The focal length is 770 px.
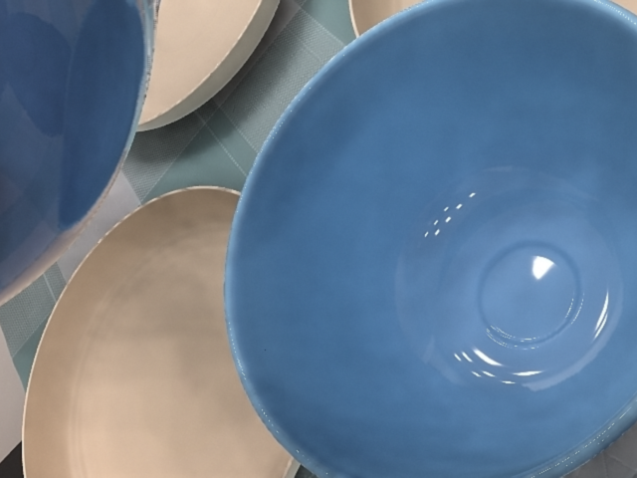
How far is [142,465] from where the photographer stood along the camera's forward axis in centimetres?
39.7

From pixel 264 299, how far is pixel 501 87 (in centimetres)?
12.0

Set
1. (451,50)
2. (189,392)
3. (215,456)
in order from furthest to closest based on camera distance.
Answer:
(189,392), (215,456), (451,50)

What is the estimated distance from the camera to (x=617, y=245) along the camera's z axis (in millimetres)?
283

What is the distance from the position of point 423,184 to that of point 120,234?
196mm

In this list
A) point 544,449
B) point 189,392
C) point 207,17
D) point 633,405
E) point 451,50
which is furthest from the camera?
point 207,17

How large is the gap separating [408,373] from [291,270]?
0.204ft

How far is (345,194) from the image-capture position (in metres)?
0.317

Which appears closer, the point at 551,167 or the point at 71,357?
the point at 551,167

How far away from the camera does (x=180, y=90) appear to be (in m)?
0.484

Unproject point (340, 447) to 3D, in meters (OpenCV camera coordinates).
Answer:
(0.007, 0.068, 0.251)

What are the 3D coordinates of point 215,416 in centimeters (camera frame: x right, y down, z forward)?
(-5.0, 8.7, 37.9)

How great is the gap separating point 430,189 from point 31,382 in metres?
0.257

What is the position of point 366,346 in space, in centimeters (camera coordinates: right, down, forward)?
(1.9, 4.3, 30.8)

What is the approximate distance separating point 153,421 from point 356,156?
186mm

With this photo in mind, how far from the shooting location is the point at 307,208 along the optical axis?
30.9cm

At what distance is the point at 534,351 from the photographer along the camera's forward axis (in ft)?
0.955

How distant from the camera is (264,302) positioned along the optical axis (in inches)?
11.38

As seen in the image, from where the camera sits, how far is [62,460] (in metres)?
0.424

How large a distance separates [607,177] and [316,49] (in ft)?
0.655

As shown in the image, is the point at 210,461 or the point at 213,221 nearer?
the point at 210,461

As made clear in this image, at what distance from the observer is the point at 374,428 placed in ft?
0.895

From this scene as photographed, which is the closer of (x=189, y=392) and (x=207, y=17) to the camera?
(x=189, y=392)
